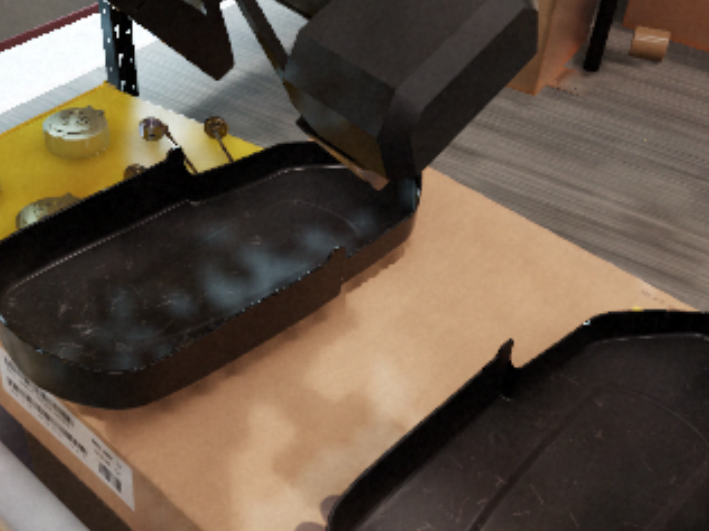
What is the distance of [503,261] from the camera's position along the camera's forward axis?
22.98 inches

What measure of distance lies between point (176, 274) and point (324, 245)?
0.101 metres

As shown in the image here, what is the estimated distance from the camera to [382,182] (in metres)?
0.301

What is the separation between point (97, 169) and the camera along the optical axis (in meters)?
1.258

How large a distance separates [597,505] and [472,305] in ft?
0.517

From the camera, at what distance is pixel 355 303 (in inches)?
20.67

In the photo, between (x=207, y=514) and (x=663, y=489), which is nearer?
(x=207, y=514)

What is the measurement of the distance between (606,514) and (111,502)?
10.12 inches

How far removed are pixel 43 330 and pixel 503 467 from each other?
256 mm

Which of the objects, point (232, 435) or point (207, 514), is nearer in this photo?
point (207, 514)

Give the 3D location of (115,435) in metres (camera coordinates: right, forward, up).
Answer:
(-0.118, 0.420, -0.084)

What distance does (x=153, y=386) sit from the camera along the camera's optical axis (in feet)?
1.353

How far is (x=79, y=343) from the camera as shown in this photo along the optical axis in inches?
18.24

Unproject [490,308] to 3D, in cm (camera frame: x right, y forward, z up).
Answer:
(8.7, 54.0, -2.7)

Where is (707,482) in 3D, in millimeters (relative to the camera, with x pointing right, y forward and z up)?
(183, 438, -113)

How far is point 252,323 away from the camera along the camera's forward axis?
1.470ft

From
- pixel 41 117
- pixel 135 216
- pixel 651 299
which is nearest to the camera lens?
pixel 135 216

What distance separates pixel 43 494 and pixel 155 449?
0.086m

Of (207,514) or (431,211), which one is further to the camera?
(431,211)

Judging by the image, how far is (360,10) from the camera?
0.695ft

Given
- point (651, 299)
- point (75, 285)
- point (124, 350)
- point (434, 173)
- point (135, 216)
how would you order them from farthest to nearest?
point (434, 173)
point (651, 299)
point (135, 216)
point (75, 285)
point (124, 350)

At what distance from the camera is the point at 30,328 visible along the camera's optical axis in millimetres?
462

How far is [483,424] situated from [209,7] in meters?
0.283
